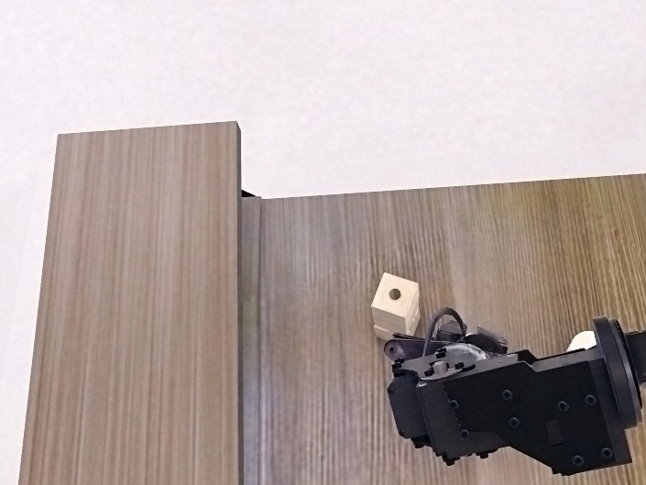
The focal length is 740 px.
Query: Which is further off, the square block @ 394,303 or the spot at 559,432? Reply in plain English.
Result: The square block @ 394,303 lies farther out.
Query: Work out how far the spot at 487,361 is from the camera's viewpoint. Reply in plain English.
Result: I'd estimate 342 mm.
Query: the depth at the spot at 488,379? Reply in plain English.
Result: Estimated at 318 mm.
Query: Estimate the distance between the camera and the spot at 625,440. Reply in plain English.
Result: Roughly 306 mm from the viewpoint.
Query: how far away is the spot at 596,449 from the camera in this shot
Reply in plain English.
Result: Close to 307 mm.
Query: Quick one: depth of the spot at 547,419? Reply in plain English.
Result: Maybe 312 mm.
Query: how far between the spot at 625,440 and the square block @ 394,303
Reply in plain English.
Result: Approximately 282 mm.
